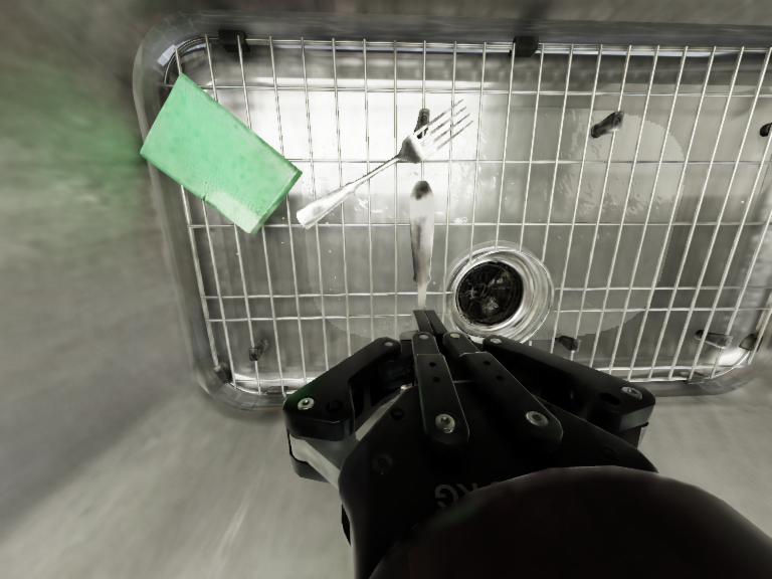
**Question:** Tell me the sideways distance I'd have to cover to line up with the sink bottom grid located at (561, 216). (in millimetres) Just the number. Positive means left.
**Answer:** -179

**Question:** Please report the left/right offset of the green sponge located at (253, 188) from the gripper. (in millimetres) Just the number. Use signs: + is left.
**Answer:** 143

**Question:** If the gripper moves 80 mm in the direction it points, is it still short of the sink bottom grid located at (561, 216), or not? True or false?
**Answer:** true

**Question:** Is the small steel fork located at (410, 146) still farther away than 140 mm along the line the tool tip is pointing? True or false?
**Answer:** false

**Question:** What forward advance puts the fingertips level with the green sponge located at (253, 188) in millimetres? Just the number.
**Answer:** 90

**Question:** Please report the up or down distance, in the wrist camera image, between the gripper's pointing line and the small steel fork located at (410, 146). (in millimetres) Just the number. Use signs: + is up.
**Answer:** 135

